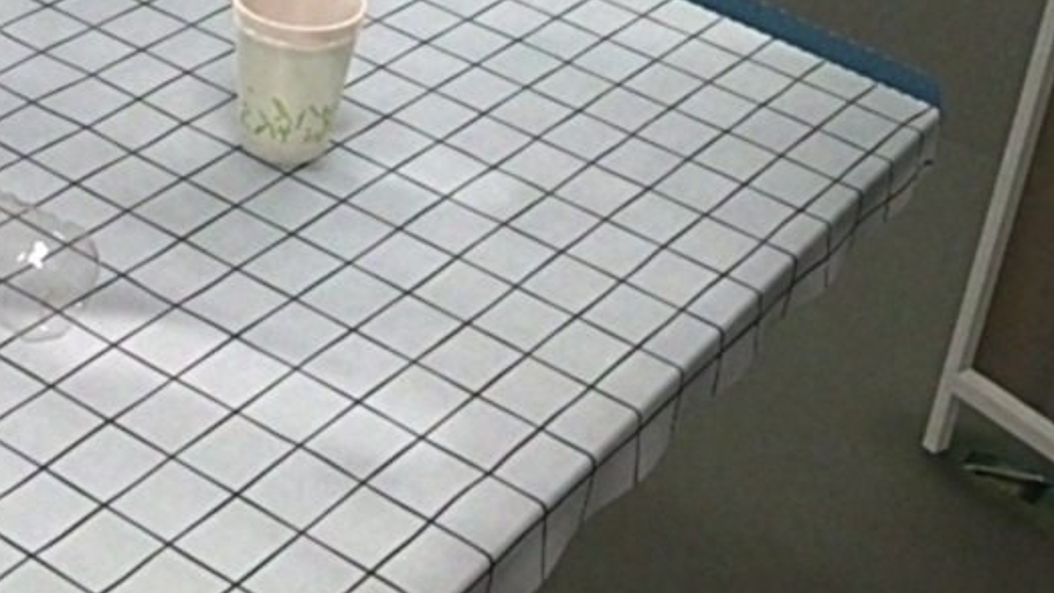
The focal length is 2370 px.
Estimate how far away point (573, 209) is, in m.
1.31
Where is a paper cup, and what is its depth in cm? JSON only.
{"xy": [278, 17], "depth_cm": 133.9}
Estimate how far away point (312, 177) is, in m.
1.31
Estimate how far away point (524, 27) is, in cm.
149.5
